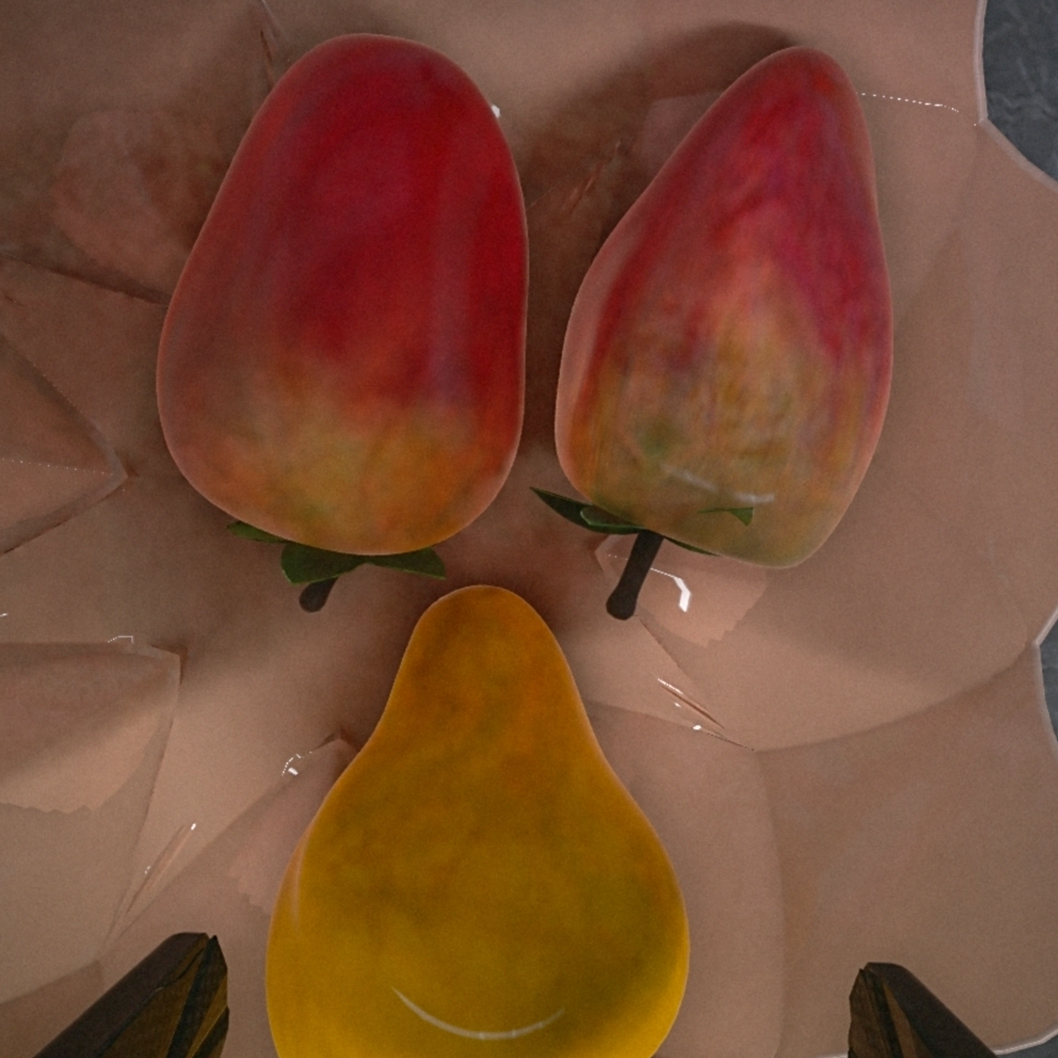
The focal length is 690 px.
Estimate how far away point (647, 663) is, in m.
0.146
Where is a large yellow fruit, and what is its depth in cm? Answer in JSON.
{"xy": [437, 995], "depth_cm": 8.5}
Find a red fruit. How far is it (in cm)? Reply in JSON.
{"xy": [338, 265], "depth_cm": 8.3}
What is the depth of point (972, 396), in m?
0.120
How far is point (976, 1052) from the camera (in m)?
0.070
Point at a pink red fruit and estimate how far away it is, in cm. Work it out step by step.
Pixel: (755, 218)
Endpoints: (684, 548), (803, 46)
Size in the image = sqrt((803 - 684)^2 + (548 - 46)^2) = 516 px
Real size ≈ 7.1 cm
Distance = focal length * real size / size in the image = 690 * 7.1 / 516 = 9.5 cm
